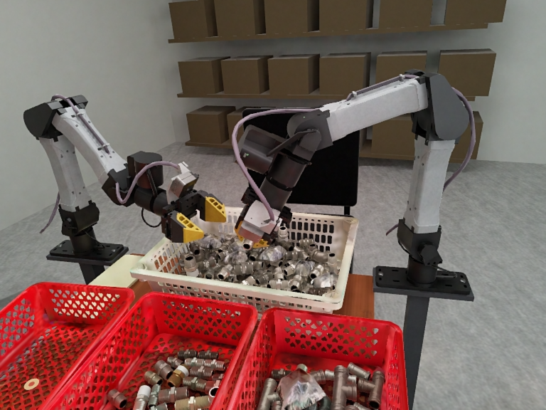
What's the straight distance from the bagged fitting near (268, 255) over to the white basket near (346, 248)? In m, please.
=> 0.192 m
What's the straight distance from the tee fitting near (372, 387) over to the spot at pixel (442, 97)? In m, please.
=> 0.498 m
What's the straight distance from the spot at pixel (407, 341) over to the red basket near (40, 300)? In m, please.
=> 0.850 m
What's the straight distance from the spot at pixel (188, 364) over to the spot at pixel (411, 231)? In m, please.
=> 0.506 m
